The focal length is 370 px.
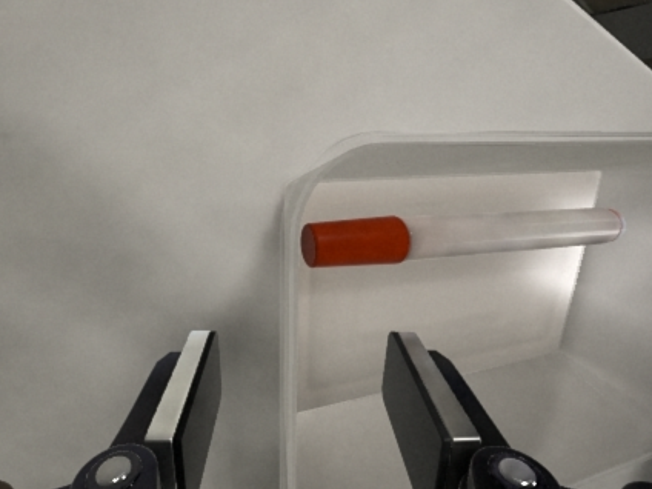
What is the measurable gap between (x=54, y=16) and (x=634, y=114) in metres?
0.21

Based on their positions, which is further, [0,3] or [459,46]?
[459,46]

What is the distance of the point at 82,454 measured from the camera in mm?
112

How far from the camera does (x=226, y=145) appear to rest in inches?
4.08

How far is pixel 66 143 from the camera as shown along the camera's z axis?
3.40 inches

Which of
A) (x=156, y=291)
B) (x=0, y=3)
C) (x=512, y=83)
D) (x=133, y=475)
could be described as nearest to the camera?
(x=133, y=475)

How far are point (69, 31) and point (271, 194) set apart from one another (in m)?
0.07

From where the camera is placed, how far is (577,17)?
0.14m

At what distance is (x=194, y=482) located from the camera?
70 mm

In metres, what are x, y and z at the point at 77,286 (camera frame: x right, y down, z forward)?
(-0.072, 0.011, 0.097)

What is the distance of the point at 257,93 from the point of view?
0.10 m

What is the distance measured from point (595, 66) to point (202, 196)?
0.15 m

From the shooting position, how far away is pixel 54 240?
0.09m

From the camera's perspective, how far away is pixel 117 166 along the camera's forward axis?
0.09 metres

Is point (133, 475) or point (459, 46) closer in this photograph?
point (133, 475)

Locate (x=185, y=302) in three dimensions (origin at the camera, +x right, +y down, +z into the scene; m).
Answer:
(-0.046, 0.017, 0.112)

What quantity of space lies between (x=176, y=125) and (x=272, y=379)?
92 millimetres
